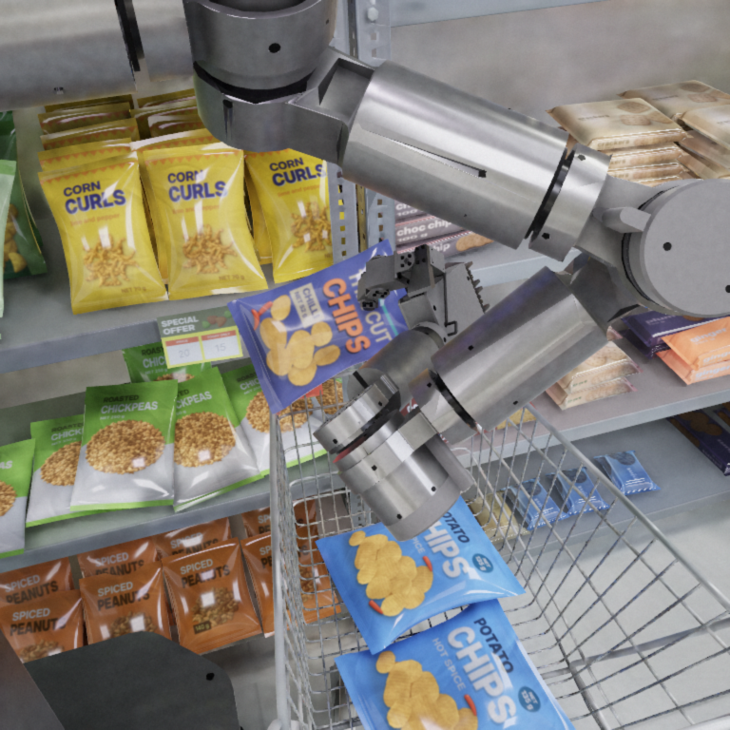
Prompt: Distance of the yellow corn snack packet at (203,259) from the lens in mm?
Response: approximately 979 millimeters

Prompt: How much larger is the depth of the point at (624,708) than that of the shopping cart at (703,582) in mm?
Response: approximately 734 millimeters

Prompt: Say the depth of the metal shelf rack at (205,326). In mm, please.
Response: approximately 977 millimeters

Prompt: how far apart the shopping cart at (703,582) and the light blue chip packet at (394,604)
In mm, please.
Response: approximately 421 millimeters

